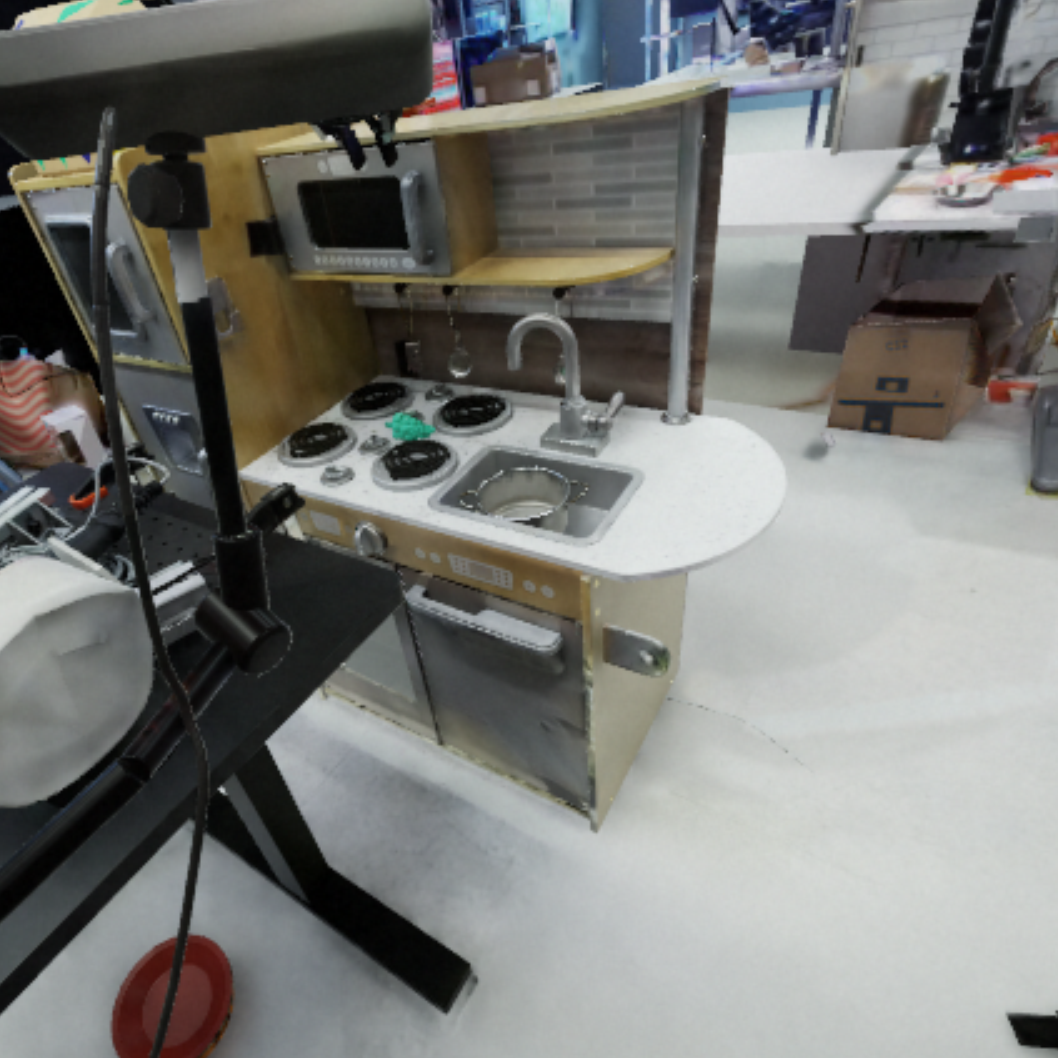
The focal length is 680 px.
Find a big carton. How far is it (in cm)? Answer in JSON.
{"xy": [919, 333], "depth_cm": 168.8}
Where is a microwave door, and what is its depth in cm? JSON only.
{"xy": [358, 226], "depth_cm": 97.6}
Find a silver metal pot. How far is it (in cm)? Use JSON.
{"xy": [503, 488], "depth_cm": 99.2}
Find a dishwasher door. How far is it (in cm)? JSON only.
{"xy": [531, 699], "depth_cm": 101.4}
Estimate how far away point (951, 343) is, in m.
1.663
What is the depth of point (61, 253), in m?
1.012
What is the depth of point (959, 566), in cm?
144.6
